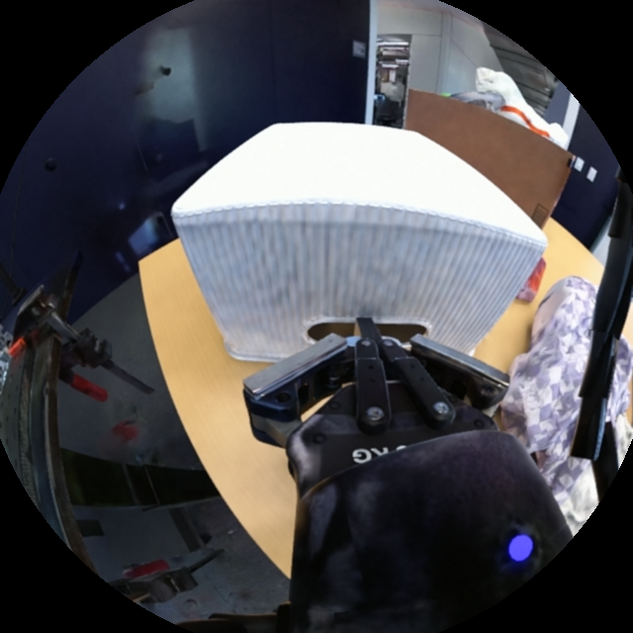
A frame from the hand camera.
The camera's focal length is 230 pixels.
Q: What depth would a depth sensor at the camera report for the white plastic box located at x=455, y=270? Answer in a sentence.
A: By my estimate, the white plastic box located at x=455, y=270 is 0.132 m from the camera.
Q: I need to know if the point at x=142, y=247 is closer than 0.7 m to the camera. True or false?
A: False.
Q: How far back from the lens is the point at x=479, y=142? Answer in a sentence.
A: The distance between the lens and the point at x=479, y=142 is 0.371 m.
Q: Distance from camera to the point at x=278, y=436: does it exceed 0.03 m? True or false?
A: True.
